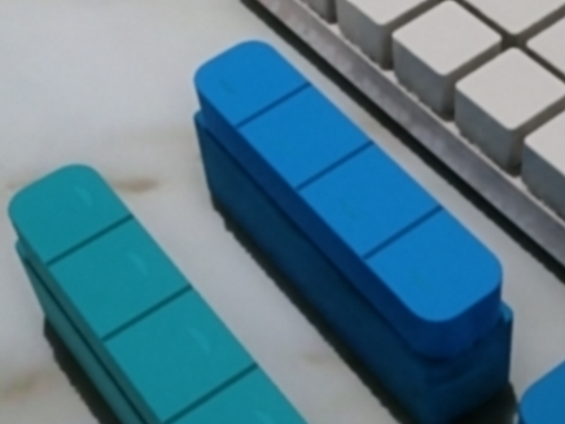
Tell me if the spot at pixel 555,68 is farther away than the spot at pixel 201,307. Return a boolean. true
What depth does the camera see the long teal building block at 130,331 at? 12.1 in
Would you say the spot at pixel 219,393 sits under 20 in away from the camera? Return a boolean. true
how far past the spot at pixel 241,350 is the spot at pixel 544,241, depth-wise 2.7 in
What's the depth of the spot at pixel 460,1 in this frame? 16.2 in
